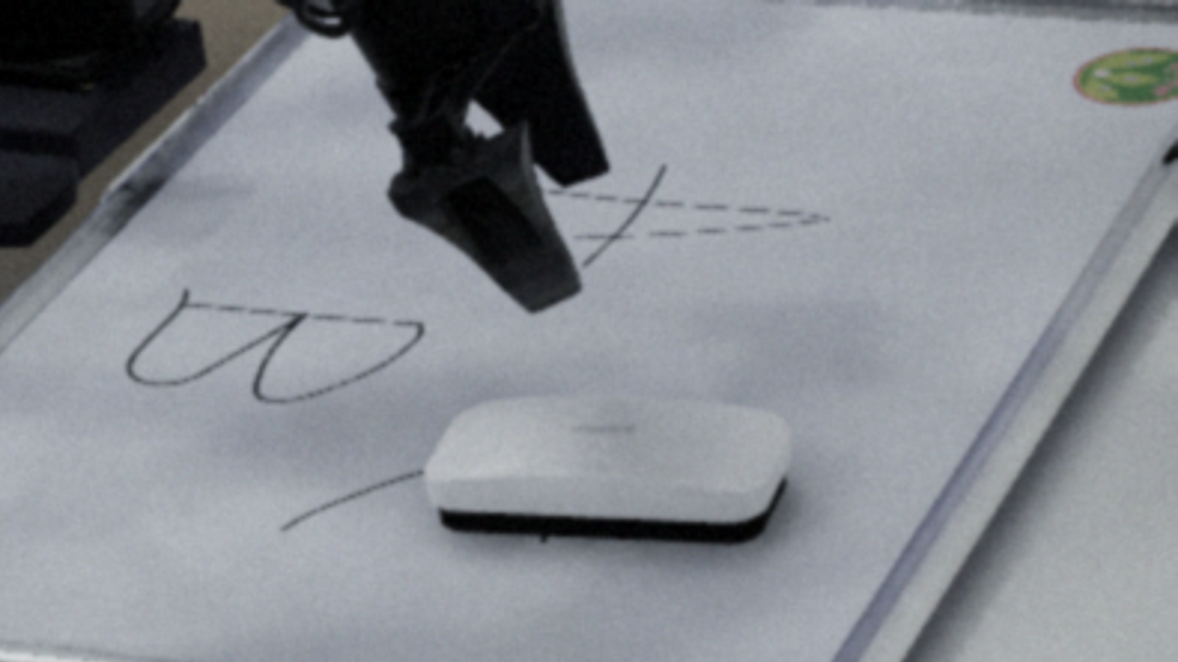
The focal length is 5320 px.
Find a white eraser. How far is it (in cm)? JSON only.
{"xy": [609, 445], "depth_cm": 192.4}
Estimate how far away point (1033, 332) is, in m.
2.021
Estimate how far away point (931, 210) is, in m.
2.121
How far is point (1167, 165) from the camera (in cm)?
212.7
